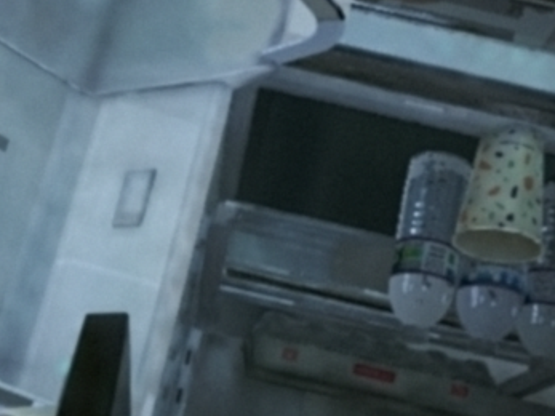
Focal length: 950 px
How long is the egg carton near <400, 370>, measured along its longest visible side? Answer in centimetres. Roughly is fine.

28cm

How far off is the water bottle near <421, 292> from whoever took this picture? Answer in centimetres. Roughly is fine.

92cm

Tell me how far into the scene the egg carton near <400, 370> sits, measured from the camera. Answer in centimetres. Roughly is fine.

103cm

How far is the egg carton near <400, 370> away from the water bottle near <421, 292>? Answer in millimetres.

144mm

